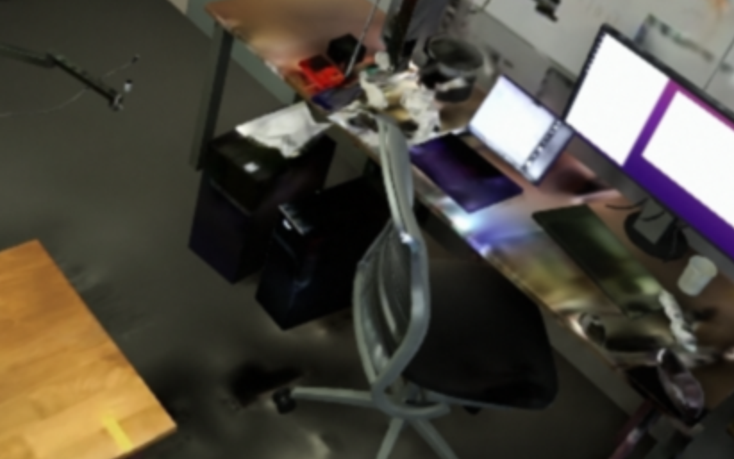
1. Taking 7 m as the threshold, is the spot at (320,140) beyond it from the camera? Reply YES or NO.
NO
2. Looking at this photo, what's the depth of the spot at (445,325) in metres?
About 2.71 m
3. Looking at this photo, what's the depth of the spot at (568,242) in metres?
About 2.77 m
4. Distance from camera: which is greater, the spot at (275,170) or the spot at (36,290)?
The spot at (275,170)
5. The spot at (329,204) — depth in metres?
About 3.07 m
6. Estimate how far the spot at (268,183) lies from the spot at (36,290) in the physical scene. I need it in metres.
About 1.08 m
